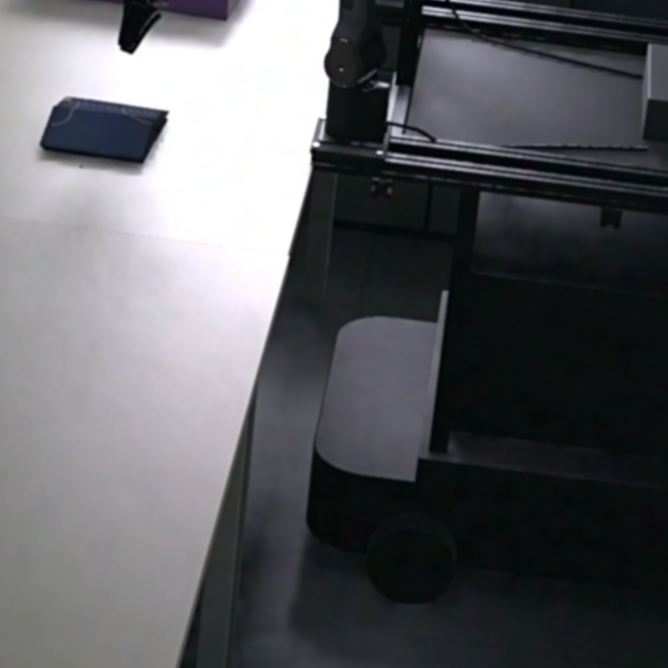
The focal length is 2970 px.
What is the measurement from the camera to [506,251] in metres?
4.670

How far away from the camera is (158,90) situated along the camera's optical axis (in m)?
4.549

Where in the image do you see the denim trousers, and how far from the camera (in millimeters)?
(119,142), 4309 millimeters

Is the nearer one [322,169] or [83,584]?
[83,584]

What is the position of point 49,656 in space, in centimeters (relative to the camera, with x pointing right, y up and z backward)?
(-30.4, -34.4, -318.1)

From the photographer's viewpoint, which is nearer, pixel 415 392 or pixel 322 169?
pixel 322 169

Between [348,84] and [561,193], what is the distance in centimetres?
35.2

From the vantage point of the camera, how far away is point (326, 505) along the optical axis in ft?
15.523

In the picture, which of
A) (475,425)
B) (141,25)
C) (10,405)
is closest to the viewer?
(10,405)

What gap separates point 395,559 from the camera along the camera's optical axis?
184.39 inches

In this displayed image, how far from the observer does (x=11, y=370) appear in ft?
12.227

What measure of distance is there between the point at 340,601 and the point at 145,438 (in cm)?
116.6

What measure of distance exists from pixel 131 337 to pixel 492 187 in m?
0.744

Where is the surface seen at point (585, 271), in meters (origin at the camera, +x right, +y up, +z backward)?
(0.393, 0.098, -4.634)

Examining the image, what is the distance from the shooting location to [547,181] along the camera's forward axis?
433.4 cm

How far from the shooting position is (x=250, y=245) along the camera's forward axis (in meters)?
4.106

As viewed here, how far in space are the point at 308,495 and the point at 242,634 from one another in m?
0.301

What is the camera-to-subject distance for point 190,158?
4340 millimetres
